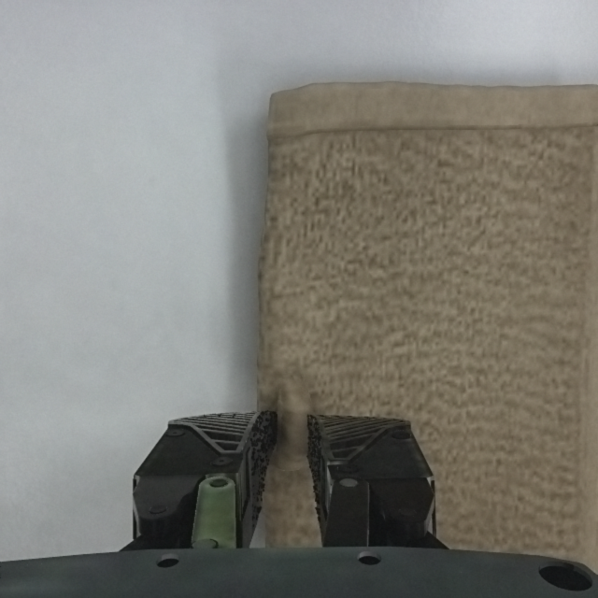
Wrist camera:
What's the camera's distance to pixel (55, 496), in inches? around 7.7 inches
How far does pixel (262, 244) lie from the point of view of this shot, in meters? around 0.193 meters
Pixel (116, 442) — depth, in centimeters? around 19.9 centimeters
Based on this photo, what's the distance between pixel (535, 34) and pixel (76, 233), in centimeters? around 19.9 centimeters
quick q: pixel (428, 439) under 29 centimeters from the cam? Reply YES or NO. YES
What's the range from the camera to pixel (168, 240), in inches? around 7.7 inches
